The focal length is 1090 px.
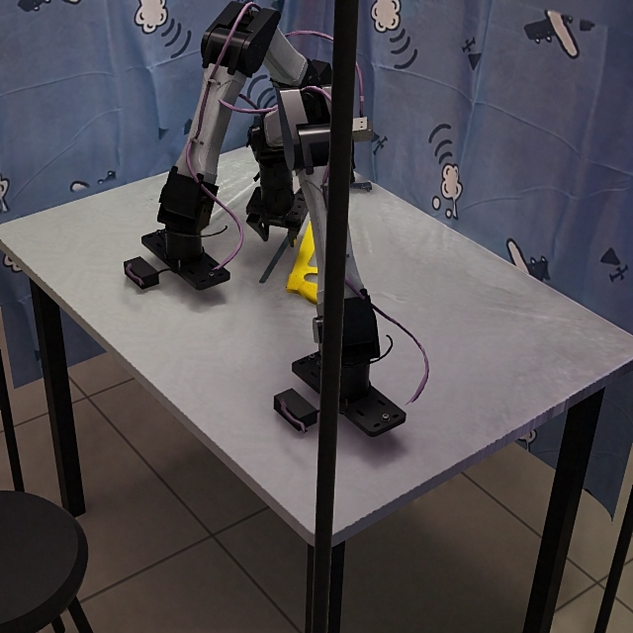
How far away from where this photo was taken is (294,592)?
2.315 m

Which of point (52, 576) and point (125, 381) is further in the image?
point (125, 381)

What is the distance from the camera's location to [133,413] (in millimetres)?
2782

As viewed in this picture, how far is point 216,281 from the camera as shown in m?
1.860

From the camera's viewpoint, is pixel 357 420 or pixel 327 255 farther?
pixel 357 420

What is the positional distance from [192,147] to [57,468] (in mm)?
911

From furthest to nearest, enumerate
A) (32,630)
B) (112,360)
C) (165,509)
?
1. (112,360)
2. (165,509)
3. (32,630)

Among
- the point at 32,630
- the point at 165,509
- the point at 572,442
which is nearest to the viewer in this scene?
the point at 32,630

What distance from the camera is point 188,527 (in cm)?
246.2

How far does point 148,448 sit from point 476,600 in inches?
34.57

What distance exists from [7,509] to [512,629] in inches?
41.70

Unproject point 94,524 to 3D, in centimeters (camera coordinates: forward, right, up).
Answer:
(246.1, -50.0, -46.9)

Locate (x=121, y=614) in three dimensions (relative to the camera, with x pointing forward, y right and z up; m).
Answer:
(2.255, -0.403, -0.616)

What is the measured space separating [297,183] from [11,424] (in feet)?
2.887

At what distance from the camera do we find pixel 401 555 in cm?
241.0

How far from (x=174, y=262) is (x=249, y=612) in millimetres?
808

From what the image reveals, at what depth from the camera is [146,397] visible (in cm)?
283.9

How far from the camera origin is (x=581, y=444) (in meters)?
1.912

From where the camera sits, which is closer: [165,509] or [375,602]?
[375,602]

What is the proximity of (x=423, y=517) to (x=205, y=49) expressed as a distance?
120.6 cm

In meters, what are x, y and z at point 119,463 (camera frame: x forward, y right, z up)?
(2.629, -0.475, -0.354)

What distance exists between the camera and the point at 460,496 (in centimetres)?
256.9

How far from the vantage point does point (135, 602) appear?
2.281 m
